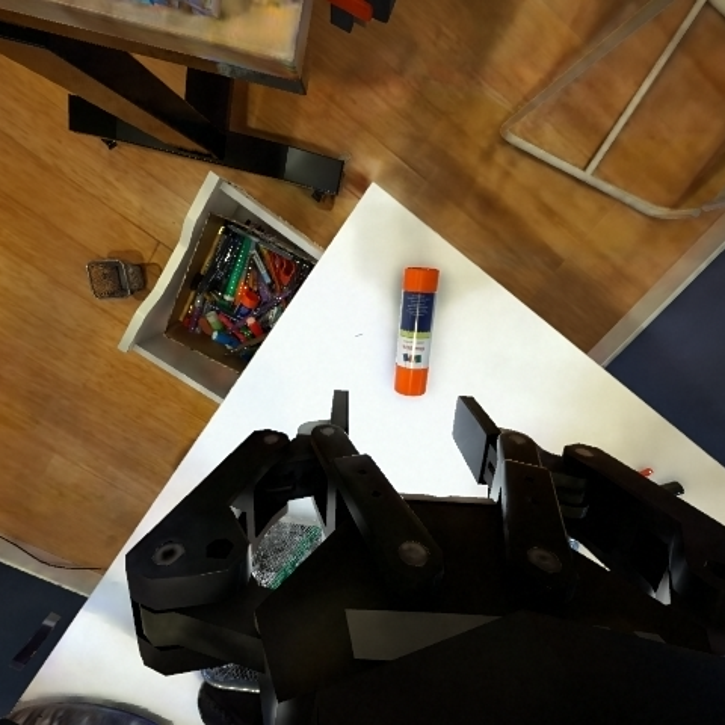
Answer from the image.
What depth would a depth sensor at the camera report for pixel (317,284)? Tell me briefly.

Roughly 12.0 inches.

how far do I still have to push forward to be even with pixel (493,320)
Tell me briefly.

That'd be 5.9 inches.

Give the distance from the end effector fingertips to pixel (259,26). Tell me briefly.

9.4 inches.

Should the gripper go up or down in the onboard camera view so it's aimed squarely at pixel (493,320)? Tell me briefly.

Up, in its own frame.

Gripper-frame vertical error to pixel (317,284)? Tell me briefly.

You need 1.7 inches up.

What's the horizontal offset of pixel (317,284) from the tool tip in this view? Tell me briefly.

About 2.0 inches left, I think.

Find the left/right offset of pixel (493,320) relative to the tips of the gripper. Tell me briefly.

About 3.9 inches right.

